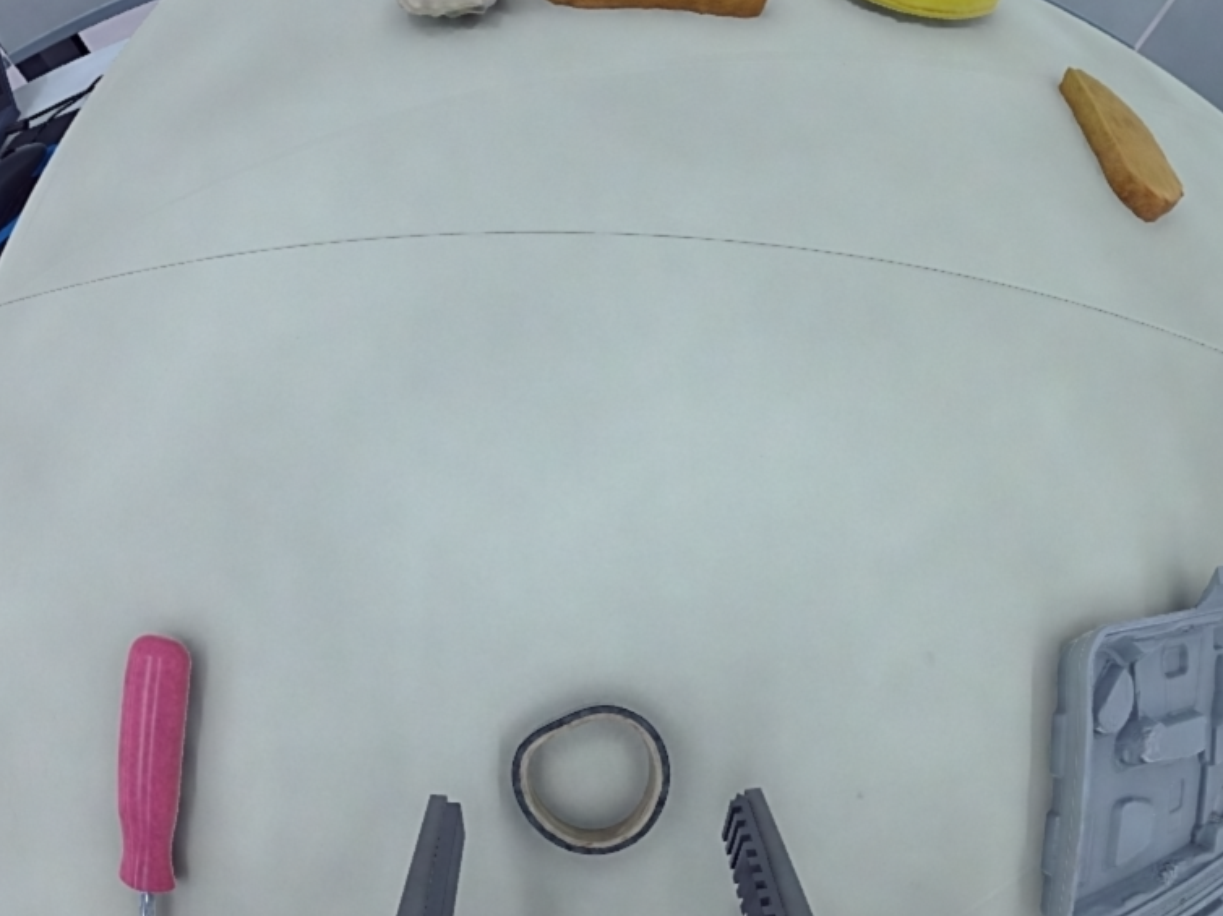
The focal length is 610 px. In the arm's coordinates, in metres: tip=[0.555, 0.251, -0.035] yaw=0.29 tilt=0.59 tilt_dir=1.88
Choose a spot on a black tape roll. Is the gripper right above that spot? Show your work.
Black tape roll: at (639, 826)
Going straight down, the gripper lands at: (589, 778)
Gap right in the picture ≈ 0.013 m
Gap up in the picture ≈ -0.011 m
Picture right, in the arm's axes = (cos(yaw), sin(yaw)) = (cos(0.29), sin(0.29)) = (0.958, 0.286)
Picture up, in the arm's axes = (-sin(yaw), cos(yaw)) = (-0.286, 0.958)
Move = gap right × picture right + gap up × picture up = 0.013 × (0.958, 0.286) + (-0.011) × (-0.286, 0.958) = (0.016, -0.007) m
Goal = tip + move = (0.555, 0.251) + (0.016, -0.007) = (0.571, 0.244) m
Distance to move = √(0.016² + (-0.007)²) = 0.017 m
Lined up (within 0.02 m)? 0.017 < 0.02, so yes
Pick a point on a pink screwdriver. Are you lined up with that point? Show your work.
Pink screwdriver: at (137, 782)
Going straight down, the gripper lands at: (589, 778)
Gap right in the picture ≈ -0.137 m
Gap up in the picture ≈ -0.011 m
Picture right, in the arm's axes = (cos(yaw), sin(yaw)) = (cos(0.29), sin(0.29)) = (0.958, 0.286)
Picture up, in the arm's axes = (-sin(yaw), cos(yaw)) = (-0.286, 0.958)
Move = gap right × picture right + gap up × picture up = -0.137 × (0.958, 0.286) + (-0.011) × (-0.286, 0.958) = (-0.128, -0.050) m
Goal = tip + move = (0.555, 0.251) + (-0.128, -0.050) = (0.427, 0.201) m
Distance to move = √((-0.128)² + (-0.050)²) = 0.137 m
Lined up (within 0.02 m)? 0.137 ≥ 0.02, so no
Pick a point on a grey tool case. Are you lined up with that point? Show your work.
Grey tool case: at (1160, 743)
Going straight down, the gripper lands at: (589, 778)
Gap right in the picture ≈ 0.222 m
Gap up in the picture ≈ -0.019 m (as if seen from straight overhead; perspective puts the point's pixel above the landing spot)
Picture right, in the arm's axes = (cos(yaw), sin(yaw)) = (cos(0.29), sin(0.29)) = (0.958, 0.286)
Picture up, in the arm's axes = (-sin(yaw), cos(yaw)) = (-0.286, 0.958)
Move = gap right × picture right + gap up × picture up = 0.222 × (0.958, 0.286) + (-0.019) × (-0.286, 0.958) = (0.218, 0.045) m
Goal = tip + move = (0.555, 0.251) + (0.218, 0.045) = (0.773, 0.296) m
Distance to move = √(0.218² + 0.045²) = 0.223 m
Lined up (within 0.02 m)? 0.223 ≥ 0.02, so no
